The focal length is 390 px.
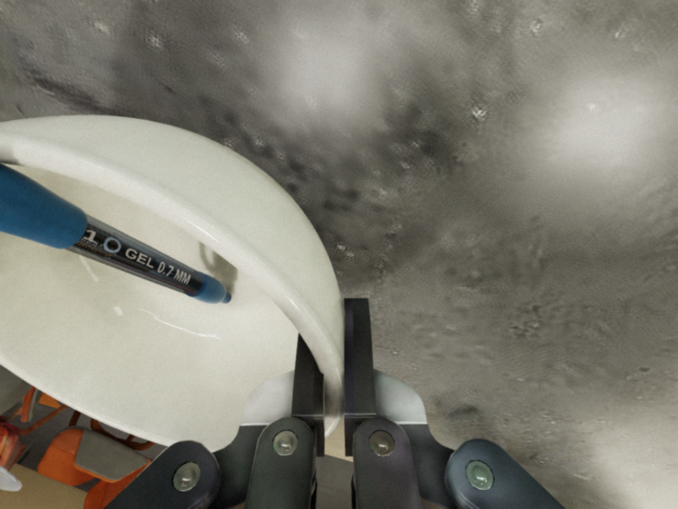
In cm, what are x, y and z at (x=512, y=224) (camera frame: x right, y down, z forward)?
(6.6, -1.1, 14.7)

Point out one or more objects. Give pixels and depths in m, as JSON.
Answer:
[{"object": "blue pen", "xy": [94, 236], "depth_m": 0.093}]

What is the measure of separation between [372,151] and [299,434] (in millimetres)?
99

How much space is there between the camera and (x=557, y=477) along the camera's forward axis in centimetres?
26.2

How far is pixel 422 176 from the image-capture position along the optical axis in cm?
14.3

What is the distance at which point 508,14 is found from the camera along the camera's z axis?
107 millimetres

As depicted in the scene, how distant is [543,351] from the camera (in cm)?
18.8

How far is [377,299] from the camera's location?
19.1cm

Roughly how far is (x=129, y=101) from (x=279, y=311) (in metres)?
0.102

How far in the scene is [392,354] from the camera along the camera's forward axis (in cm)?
21.6

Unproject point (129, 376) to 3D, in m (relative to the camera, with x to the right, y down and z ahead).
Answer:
(-0.087, 0.051, 0.161)

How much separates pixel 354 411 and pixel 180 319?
0.383ft

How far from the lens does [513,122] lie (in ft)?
0.408

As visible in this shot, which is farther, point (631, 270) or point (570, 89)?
point (631, 270)

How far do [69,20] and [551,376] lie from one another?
0.256 m

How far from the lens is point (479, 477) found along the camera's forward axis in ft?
0.240

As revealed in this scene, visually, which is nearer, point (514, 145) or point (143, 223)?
point (514, 145)

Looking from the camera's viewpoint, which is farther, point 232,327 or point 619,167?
point 232,327
